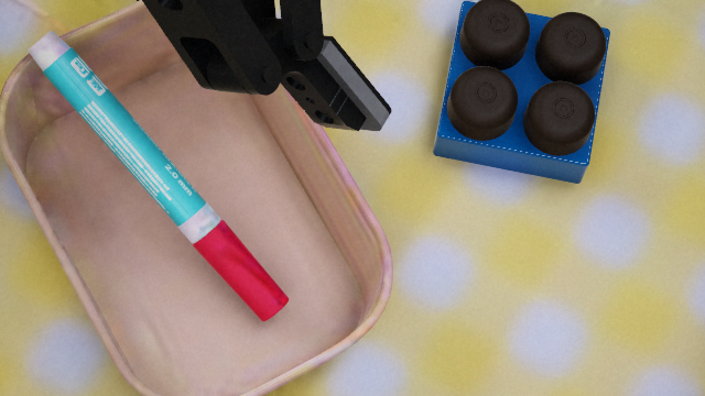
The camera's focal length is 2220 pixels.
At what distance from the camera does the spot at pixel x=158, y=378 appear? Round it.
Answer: Estimated at 35 inches.
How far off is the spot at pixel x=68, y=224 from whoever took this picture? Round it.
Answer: About 36 inches.
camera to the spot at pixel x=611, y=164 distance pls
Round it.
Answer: Depth: 37 inches.
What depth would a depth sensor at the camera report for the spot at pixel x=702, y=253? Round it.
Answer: 37 inches, roughly.
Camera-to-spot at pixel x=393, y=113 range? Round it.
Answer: The spot at pixel x=393, y=113 sits about 37 inches away.
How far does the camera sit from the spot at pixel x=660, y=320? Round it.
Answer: It's about 36 inches away.
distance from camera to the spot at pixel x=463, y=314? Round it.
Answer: Estimated at 36 inches.
